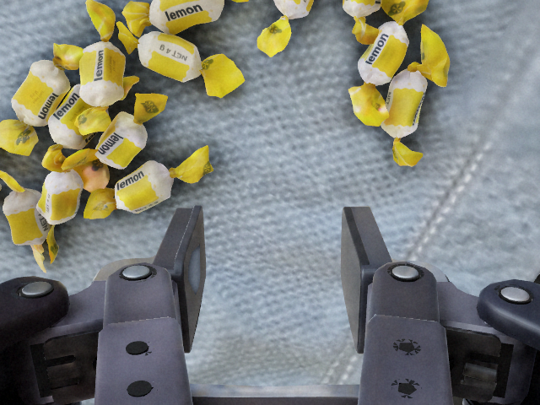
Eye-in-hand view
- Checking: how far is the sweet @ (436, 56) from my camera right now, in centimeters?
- About 22.8 cm.
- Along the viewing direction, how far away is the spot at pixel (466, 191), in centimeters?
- I'd estimate 26.5 cm.
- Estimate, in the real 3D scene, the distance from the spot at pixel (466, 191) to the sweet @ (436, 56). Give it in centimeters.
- 6.8 cm
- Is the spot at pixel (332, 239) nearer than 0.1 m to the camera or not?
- No.
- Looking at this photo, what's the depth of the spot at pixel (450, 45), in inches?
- That's 9.5 in.
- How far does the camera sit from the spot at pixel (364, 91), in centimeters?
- Depth: 23.5 cm.
